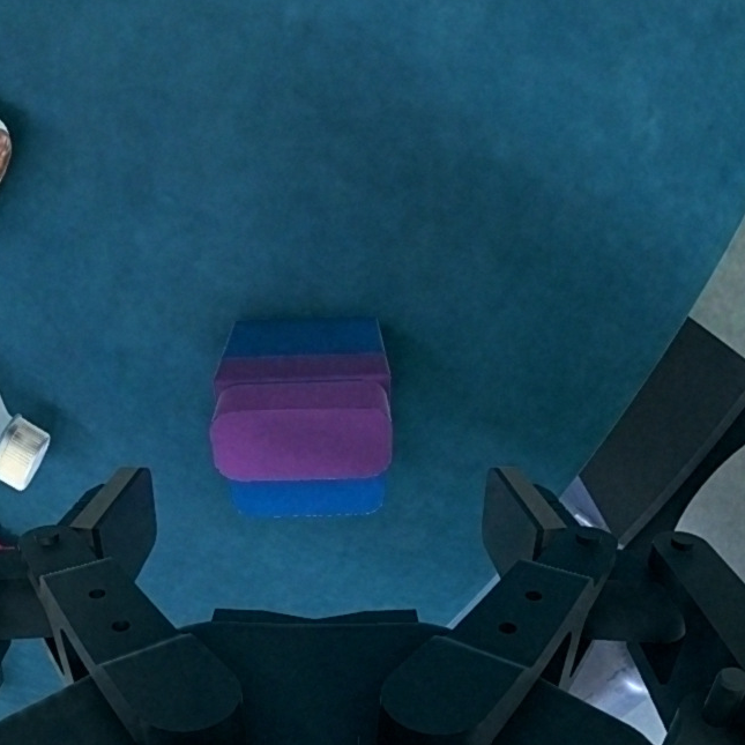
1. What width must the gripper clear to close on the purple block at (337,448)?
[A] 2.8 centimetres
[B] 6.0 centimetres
B
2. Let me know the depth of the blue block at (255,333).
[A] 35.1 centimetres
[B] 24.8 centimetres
B
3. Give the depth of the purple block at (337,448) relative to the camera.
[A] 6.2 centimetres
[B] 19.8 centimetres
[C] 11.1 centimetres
B
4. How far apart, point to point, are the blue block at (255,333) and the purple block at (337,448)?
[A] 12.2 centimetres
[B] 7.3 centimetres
B
